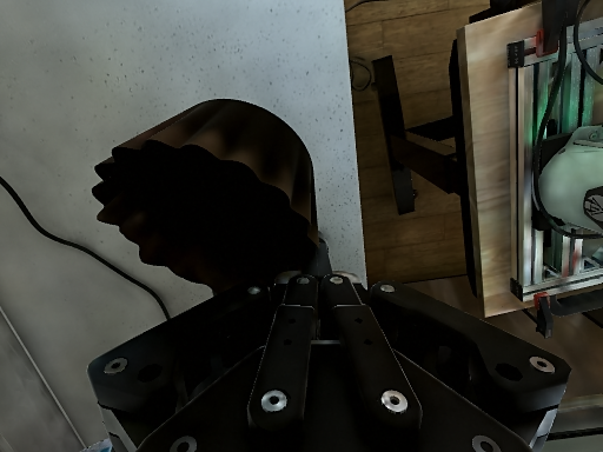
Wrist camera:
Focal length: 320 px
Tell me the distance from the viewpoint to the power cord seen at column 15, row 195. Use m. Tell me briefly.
Roughly 0.431 m.

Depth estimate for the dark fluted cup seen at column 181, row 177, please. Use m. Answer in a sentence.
I'd estimate 0.219 m.

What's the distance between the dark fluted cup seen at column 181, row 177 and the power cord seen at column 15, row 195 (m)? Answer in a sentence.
I get 0.373 m.

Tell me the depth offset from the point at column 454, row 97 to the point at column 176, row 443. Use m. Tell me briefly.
Close to -0.563 m.

